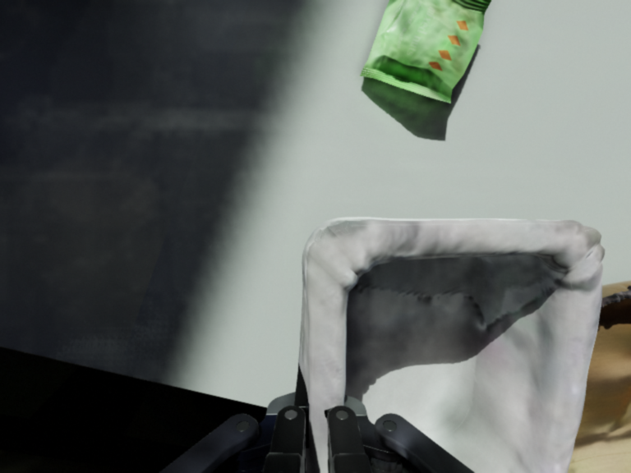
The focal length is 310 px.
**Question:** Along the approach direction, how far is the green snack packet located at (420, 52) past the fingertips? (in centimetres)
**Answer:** Approximately 12.3 cm.

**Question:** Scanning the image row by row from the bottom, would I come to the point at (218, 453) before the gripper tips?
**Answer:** Yes.

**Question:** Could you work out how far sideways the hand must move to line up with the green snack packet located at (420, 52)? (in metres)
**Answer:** Should be 0.086 m right.

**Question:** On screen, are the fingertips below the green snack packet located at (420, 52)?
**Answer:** Yes.

